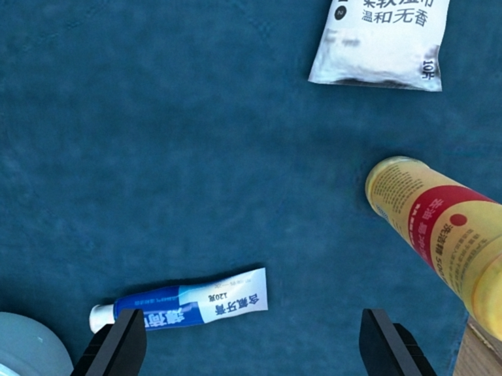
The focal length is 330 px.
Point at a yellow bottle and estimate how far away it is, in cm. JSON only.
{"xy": [462, 228], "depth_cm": 19.3}
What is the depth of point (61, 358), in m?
0.376
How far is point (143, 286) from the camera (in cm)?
37.8
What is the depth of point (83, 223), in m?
0.354
